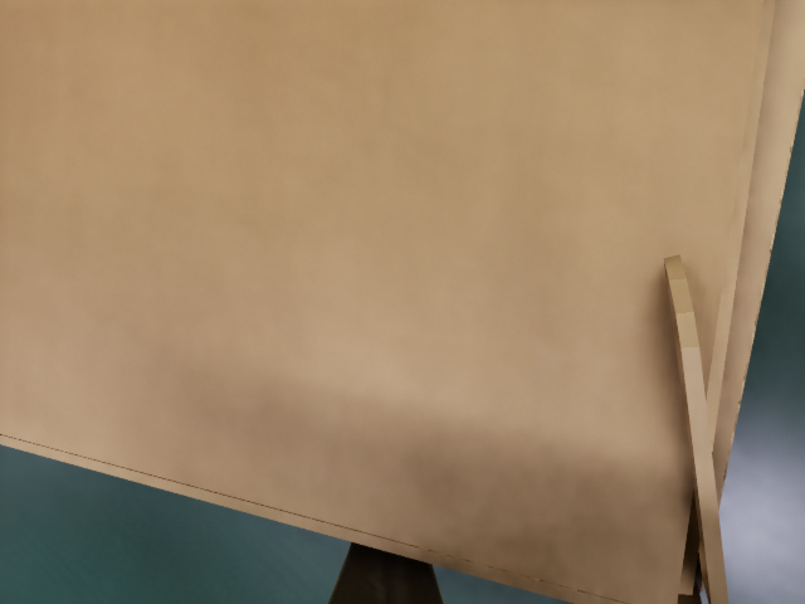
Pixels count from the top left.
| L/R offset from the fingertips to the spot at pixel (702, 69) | Right 4 cm. |
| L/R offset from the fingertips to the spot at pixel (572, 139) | Right 2 cm. |
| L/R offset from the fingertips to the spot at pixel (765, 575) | Right 8 cm. |
